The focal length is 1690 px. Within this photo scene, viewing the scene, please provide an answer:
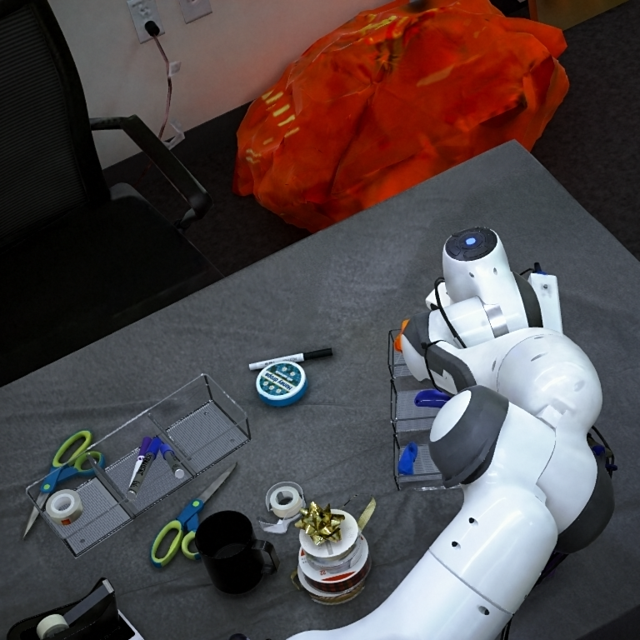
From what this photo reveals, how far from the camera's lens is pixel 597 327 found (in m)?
2.604

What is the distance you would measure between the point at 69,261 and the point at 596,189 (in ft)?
4.108

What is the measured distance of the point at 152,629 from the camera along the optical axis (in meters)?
2.379

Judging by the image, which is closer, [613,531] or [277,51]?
[613,531]

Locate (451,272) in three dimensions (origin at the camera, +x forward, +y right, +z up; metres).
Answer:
(2.192, 0.170, 0.062)

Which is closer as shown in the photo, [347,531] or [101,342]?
[347,531]

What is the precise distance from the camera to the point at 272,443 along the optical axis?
2571 mm

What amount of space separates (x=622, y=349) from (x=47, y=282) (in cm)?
125.0

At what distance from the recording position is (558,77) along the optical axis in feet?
12.575

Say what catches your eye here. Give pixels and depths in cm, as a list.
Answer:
- white ribbon spool [349, 543]: 230.4 cm
- black mug [222, 556]: 239.7 cm
- small white tape roll [280, 492]: 247.4 cm
- plaid ribbon spool [325, 579]: 232.0 cm

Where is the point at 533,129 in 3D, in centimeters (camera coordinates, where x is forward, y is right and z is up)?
(380.6, 48.1, 42.8)

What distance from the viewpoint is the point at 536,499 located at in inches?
68.26

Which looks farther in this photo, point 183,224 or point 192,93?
point 192,93

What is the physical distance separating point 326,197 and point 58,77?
628mm

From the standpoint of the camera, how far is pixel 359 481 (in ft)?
8.163

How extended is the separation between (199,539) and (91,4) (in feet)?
5.927

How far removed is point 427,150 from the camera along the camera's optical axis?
3.588 meters

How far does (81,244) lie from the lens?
11.055ft
